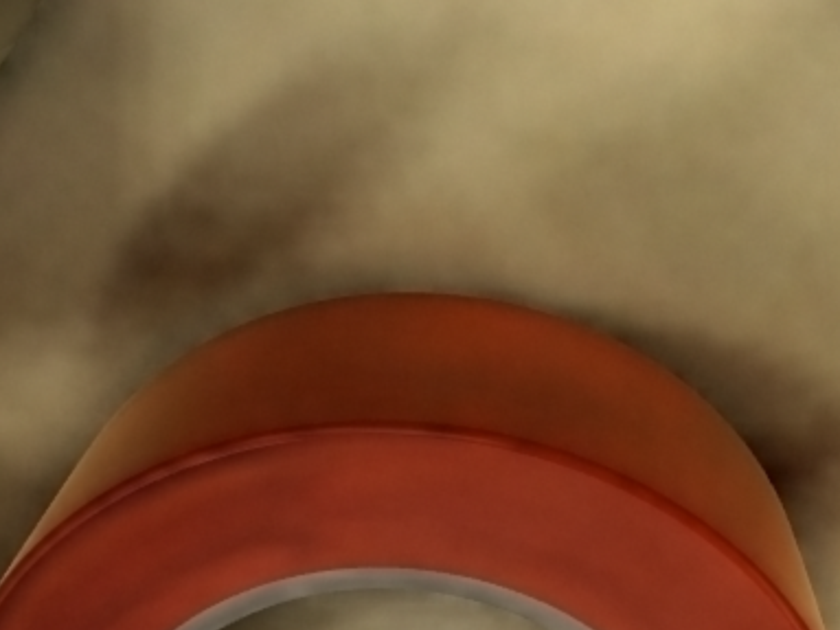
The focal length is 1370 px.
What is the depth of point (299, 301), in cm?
8.8
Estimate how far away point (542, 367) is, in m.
0.078
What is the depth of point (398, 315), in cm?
8.3
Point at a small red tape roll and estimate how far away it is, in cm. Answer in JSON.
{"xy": [518, 442], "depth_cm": 6.9}
